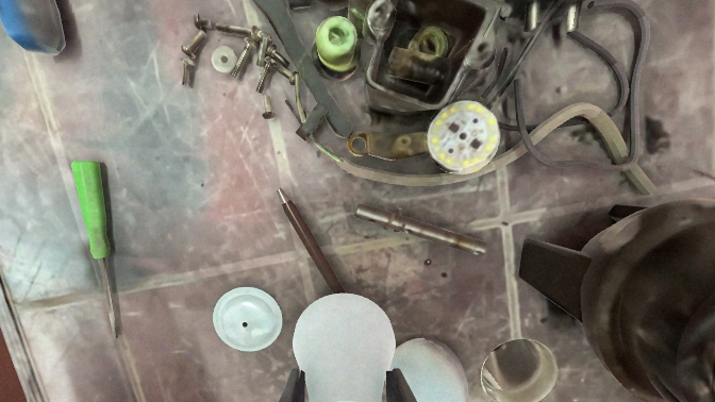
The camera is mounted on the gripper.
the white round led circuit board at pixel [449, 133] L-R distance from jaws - Right: 63 millimeters.
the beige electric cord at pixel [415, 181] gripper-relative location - Right: 47 millimeters, up: 105 millimeters, forward: 35 millimeters.
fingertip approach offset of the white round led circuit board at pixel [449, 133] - 18 millimeters.
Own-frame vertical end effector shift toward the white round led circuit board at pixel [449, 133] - Up.
